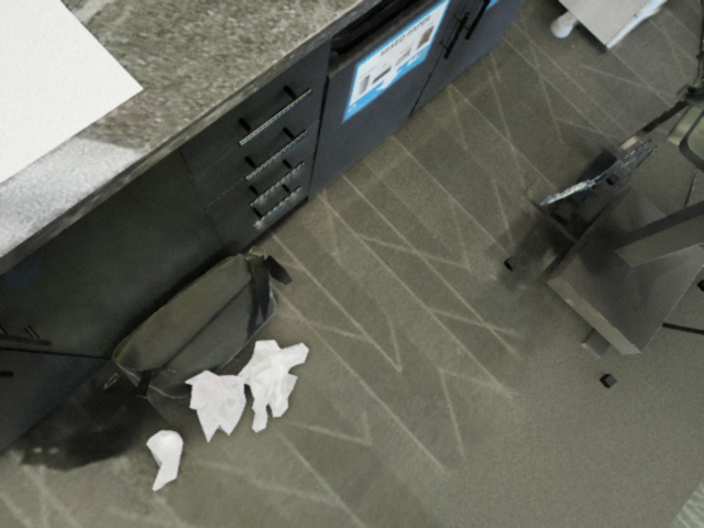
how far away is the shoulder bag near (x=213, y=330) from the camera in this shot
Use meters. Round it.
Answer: 1.3m
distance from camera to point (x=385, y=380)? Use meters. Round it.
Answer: 1.4m
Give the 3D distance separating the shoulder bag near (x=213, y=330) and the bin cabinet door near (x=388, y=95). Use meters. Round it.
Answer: 0.8m
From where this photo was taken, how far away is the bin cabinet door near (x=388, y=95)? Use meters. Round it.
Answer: 1.2m
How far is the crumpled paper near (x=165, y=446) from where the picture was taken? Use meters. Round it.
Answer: 1.3m
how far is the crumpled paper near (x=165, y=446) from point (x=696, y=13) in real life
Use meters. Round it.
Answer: 2.5m
